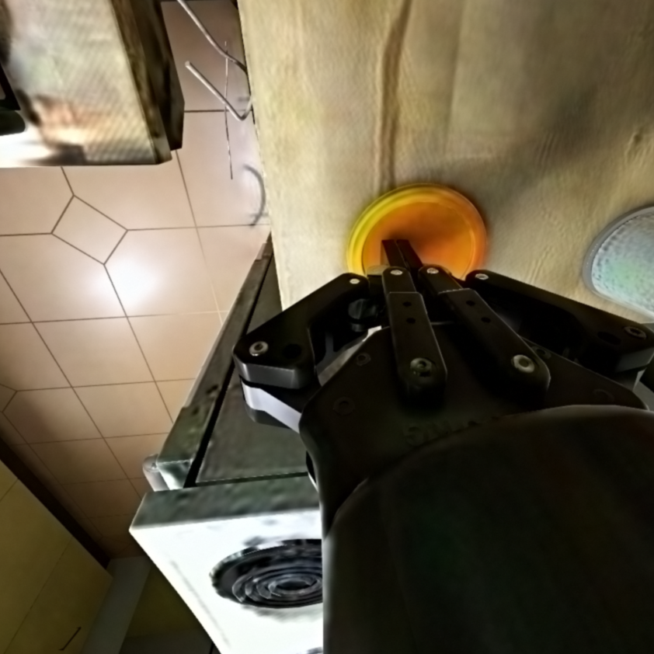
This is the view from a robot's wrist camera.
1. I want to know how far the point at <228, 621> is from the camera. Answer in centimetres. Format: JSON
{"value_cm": 54.3}
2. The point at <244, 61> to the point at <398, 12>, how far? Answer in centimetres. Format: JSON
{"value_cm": 93.8}
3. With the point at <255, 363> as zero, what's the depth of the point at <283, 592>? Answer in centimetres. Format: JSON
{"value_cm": 37.0}
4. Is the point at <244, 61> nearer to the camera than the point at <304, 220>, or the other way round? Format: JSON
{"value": "point at <304, 220>"}
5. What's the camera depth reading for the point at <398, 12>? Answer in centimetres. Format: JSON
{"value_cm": 10.0}
